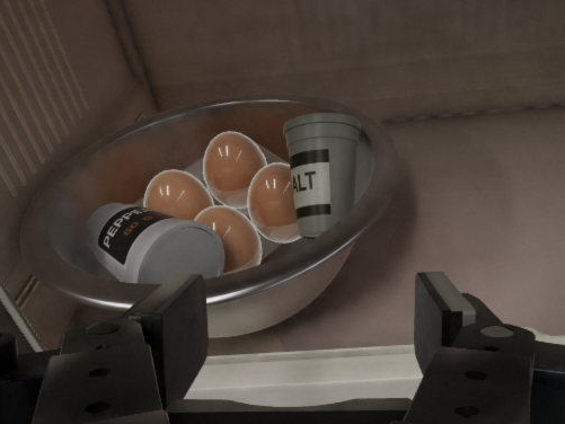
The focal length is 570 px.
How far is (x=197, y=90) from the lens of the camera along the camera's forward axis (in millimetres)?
469

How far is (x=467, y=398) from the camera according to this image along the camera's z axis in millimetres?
60

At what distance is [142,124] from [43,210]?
0.295ft

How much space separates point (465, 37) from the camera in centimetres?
41.8

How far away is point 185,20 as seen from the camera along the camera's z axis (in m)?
0.436

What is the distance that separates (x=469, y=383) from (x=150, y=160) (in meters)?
0.324

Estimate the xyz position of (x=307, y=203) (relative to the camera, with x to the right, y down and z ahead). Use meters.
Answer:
(0.013, -0.004, 0.287)

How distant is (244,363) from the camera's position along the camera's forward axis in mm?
238

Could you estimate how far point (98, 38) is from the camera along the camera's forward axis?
16.18 inches

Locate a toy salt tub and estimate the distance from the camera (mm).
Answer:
(334, 151), 287 mm

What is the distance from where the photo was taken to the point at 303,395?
228mm

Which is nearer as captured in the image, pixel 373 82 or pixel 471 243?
pixel 471 243

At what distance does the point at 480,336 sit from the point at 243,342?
22.0 cm

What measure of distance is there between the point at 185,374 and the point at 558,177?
32.2 centimetres

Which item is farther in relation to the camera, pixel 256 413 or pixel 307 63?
pixel 307 63

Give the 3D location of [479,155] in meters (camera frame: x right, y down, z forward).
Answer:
(0.144, -0.042, 0.402)

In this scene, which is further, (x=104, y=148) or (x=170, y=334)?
(x=104, y=148)

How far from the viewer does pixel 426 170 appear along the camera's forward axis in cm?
39.7
